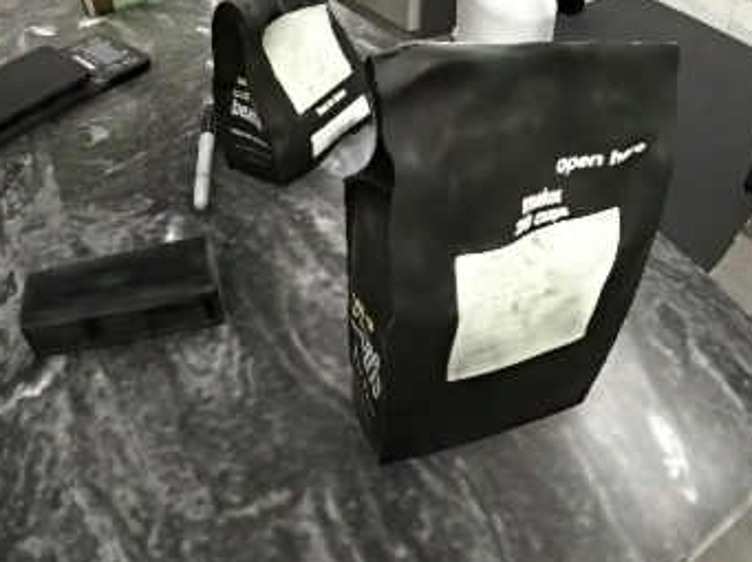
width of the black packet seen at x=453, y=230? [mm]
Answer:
127 mm
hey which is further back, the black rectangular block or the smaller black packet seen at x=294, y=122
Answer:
The smaller black packet
